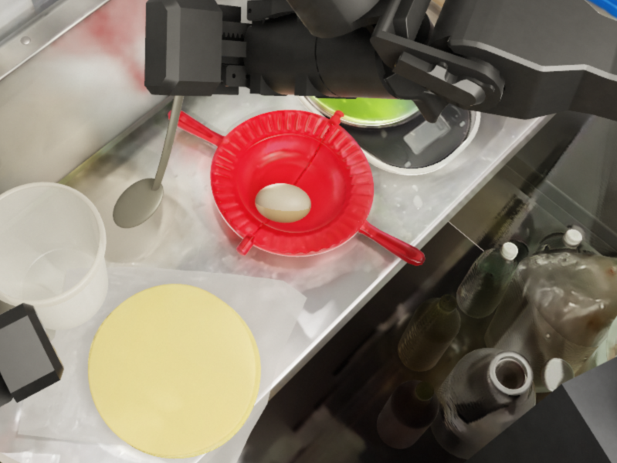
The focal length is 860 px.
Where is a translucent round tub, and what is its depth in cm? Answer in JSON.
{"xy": [36, 253], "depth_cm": 85.0}
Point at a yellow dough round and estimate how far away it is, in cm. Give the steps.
Position in the image: (148, 381)
Edges: (96, 408), (247, 332)
Apparent size = √((247 - 96)² + (408 - 332)²) = 169 px
Physical size ≈ 15.3 cm
Depth = focal length · physical size / apparent size = 860 · 15.3 / 169 = 77.9 cm
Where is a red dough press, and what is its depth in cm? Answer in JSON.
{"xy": [246, 155], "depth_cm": 88.9}
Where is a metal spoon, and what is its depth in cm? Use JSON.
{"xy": [147, 193], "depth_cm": 70.0}
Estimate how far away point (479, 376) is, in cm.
150.7
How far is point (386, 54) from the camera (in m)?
0.455
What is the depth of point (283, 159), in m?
0.906
